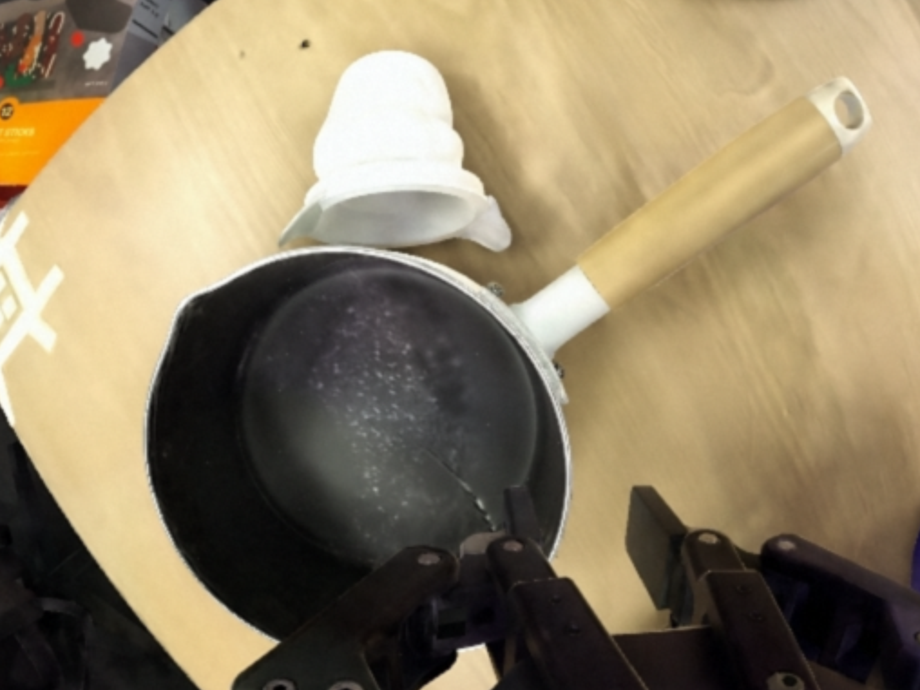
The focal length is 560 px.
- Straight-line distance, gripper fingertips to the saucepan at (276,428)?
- About 16.6 centimetres.
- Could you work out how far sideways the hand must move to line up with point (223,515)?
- Left: 14.8 centimetres.
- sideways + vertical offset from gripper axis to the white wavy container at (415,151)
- Left: 5.2 centimetres, then up: 11.5 centimetres.
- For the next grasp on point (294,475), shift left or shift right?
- Left.
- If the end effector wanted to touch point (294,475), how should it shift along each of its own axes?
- Left: 12.2 centimetres, then down: 2.6 centimetres, then forward: 10.3 centimetres.
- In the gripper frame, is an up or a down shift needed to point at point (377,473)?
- Down.
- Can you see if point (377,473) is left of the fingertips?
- Yes.
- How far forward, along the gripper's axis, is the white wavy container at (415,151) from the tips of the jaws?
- About 4.2 centimetres.
